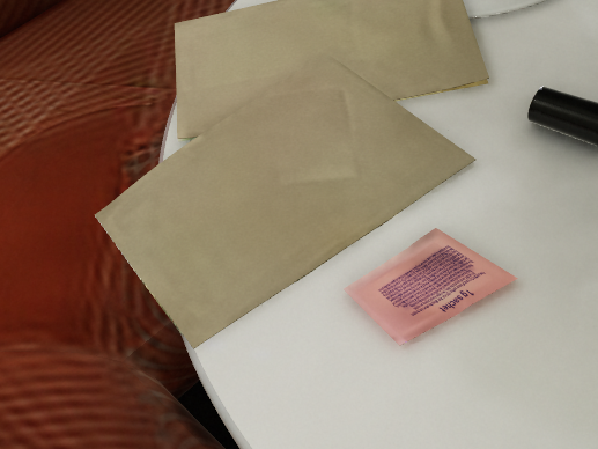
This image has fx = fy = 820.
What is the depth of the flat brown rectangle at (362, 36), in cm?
46.1
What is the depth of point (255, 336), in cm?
35.1
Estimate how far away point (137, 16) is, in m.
1.01
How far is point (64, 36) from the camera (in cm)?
100.6
